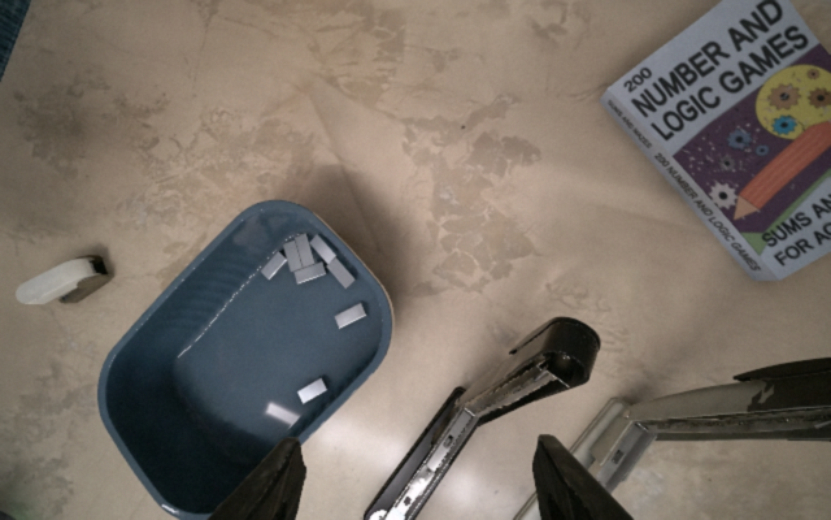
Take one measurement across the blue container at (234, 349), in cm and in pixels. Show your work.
Actual size ~ 16.6 cm
Edges: (166, 288), (312, 434)
Size in pixels = sqrt((312 - 166)**2 + (434 - 288)**2) = 206 px
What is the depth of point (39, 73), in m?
0.401
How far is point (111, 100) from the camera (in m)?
0.380
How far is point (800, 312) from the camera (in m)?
0.262
